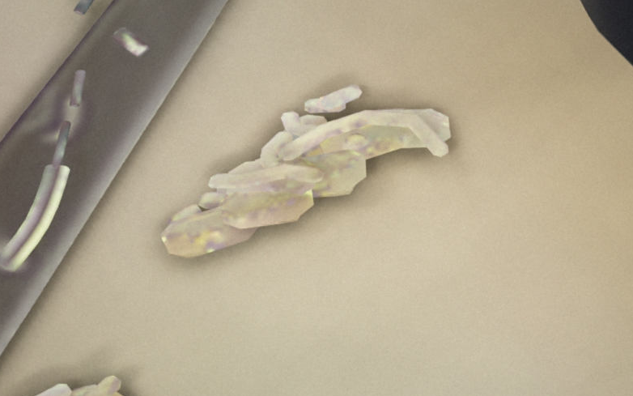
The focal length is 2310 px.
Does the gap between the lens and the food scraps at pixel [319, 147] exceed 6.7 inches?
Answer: yes
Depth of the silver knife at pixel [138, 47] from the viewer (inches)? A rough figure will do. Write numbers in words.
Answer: seventeen inches
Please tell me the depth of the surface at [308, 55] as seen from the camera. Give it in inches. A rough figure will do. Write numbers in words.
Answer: seventeen inches
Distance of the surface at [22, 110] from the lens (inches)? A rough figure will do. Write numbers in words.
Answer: seventeen inches
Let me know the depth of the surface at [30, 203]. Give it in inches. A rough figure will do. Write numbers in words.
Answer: sixteen inches
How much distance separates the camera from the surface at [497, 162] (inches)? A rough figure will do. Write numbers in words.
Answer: seventeen inches
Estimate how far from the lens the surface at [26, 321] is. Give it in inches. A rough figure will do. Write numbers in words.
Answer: sixteen inches
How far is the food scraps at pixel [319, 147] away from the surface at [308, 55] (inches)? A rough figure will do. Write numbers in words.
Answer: one inch
